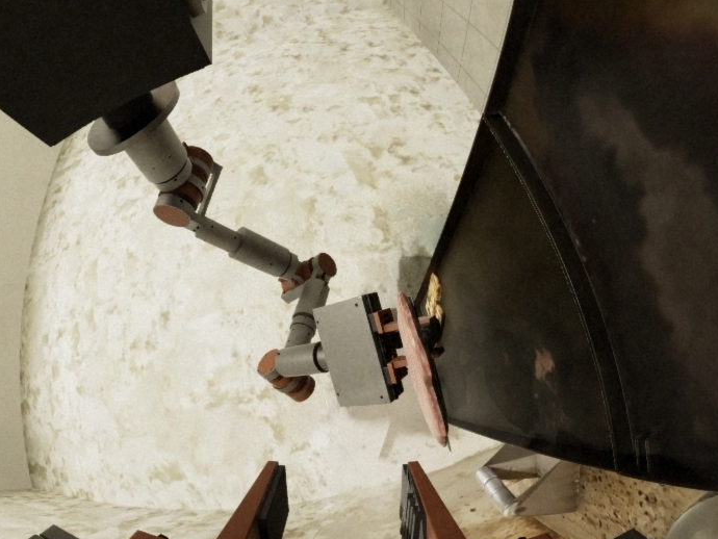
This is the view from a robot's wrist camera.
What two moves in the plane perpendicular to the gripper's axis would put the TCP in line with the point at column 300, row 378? 78 mm left, then 70 mm down
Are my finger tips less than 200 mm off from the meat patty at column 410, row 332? yes
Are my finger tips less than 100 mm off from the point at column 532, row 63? no
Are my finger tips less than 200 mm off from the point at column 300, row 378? no
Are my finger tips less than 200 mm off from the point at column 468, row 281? no
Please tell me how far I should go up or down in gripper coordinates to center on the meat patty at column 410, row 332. 56 mm up
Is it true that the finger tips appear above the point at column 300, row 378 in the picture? no
